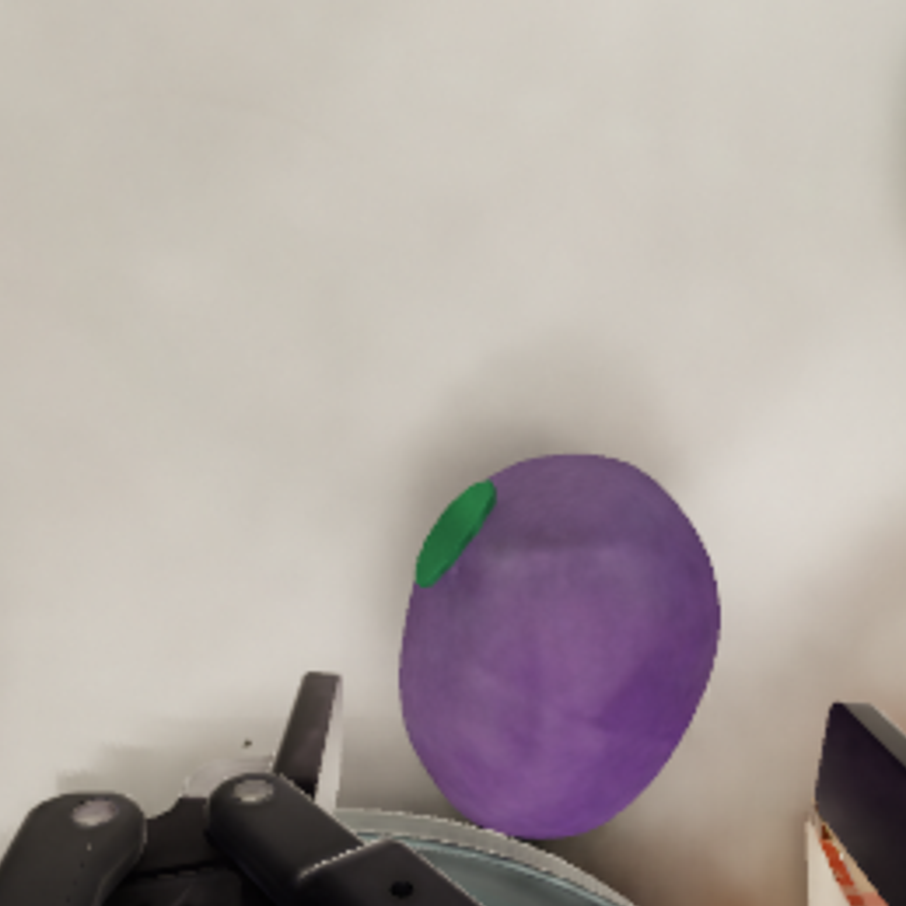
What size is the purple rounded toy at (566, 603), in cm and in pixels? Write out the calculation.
Real size ≈ 8.2 cm
Opposite edges: (520, 835), (597, 454)
Size in pixels = √((597 - 520)² + (835 - 454)²) = 389 px
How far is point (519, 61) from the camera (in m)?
0.200
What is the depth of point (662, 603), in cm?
17.0
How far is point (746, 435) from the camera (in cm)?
22.0
